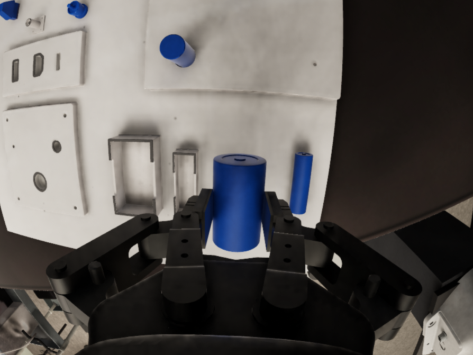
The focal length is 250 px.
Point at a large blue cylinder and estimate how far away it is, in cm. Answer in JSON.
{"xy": [240, 214], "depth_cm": 14.9}
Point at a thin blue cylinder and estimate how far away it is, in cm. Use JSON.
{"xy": [297, 196], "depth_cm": 19.6}
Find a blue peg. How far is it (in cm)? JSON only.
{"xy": [180, 56], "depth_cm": 13.9}
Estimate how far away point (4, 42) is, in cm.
17.4
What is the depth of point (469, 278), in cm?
23.1
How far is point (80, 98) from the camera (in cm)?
19.3
